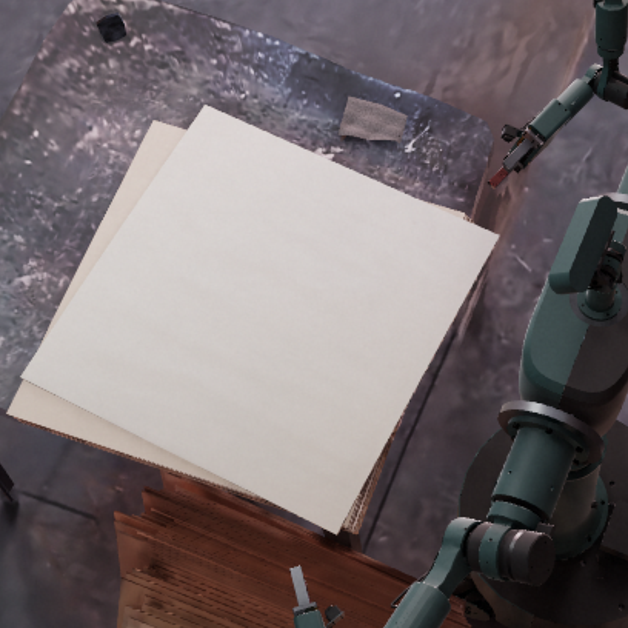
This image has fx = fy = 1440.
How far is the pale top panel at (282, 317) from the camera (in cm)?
261.7
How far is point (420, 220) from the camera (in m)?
2.60
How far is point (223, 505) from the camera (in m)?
2.70
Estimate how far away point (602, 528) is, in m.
3.05
